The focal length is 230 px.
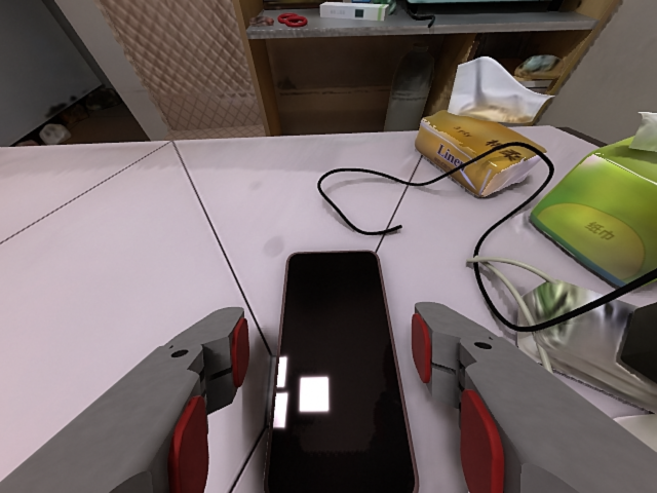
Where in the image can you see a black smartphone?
(340, 403)

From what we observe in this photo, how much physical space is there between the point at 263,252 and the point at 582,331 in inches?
9.94

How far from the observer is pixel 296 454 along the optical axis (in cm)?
13.2

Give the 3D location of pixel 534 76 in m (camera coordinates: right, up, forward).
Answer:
(0.579, 0.478, 0.634)

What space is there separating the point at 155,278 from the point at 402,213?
0.265 m

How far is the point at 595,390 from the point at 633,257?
11.0cm

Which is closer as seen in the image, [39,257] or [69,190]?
[39,257]

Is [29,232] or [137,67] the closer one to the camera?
[29,232]

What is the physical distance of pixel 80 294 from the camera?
209 millimetres

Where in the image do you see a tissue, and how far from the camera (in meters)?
(472,85), 0.281 meters

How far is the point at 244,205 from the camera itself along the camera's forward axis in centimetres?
27.2

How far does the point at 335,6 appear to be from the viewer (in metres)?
0.584

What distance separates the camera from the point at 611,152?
0.590 ft

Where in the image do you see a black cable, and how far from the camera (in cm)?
(545, 184), 24.2 cm

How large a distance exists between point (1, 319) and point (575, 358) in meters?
0.445

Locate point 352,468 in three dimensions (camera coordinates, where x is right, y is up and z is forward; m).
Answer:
(0.014, -0.126, 0.128)

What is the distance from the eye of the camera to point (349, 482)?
12.5cm

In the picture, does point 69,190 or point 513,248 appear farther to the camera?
point 69,190

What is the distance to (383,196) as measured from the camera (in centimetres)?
27.7

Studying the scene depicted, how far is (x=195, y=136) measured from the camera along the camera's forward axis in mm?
918
